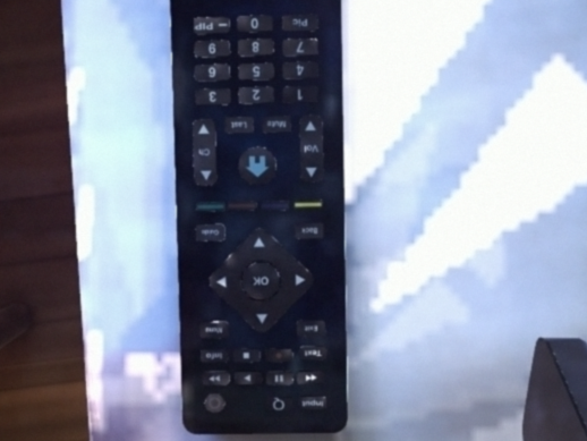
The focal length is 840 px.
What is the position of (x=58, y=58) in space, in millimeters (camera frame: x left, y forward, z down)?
(204, 734, -140)

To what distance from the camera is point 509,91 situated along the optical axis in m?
0.294

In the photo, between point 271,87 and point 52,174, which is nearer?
point 271,87

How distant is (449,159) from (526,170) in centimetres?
2.7

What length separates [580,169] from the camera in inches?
11.59

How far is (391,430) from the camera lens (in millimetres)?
301

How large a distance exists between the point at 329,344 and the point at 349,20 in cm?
11.2

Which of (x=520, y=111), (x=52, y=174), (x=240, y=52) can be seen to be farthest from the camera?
(x=52, y=174)

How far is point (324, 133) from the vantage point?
0.881 ft

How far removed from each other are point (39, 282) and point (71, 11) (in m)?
0.499

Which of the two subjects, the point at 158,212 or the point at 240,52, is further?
the point at 158,212

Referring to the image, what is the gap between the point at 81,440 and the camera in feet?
2.527

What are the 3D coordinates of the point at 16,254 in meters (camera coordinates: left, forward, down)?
(0.247, 0.752, 0.030)

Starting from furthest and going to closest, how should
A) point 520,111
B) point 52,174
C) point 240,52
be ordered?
point 52,174 → point 520,111 → point 240,52

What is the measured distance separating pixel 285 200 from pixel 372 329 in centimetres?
6.2

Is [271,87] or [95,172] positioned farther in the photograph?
[95,172]

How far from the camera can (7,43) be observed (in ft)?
2.403

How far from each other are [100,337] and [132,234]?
3.9cm

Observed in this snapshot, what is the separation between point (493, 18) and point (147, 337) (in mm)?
165

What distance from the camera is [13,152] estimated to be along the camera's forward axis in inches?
29.24

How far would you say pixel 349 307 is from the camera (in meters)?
0.299

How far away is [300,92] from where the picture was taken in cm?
26.7

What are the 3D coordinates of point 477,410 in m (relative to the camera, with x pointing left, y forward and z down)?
(-0.066, 0.300, 0.068)
